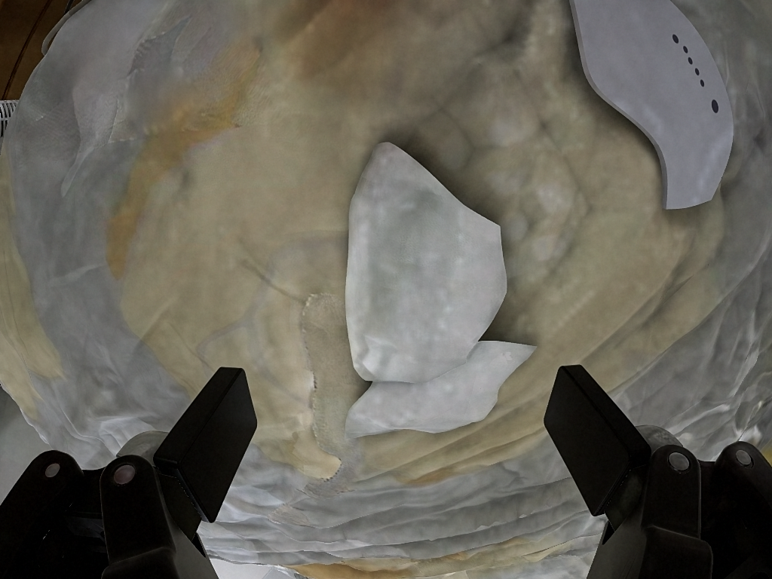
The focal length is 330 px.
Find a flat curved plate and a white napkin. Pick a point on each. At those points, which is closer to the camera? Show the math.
Flat curved plate: pixel (696, 119), depth: about 12.2 cm
White napkin: pixel (415, 327), depth: about 15.7 cm
Comparison: 12.2 < 15.7
Closer: flat curved plate
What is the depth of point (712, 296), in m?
0.165
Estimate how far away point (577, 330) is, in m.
0.178
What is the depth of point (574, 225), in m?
0.180
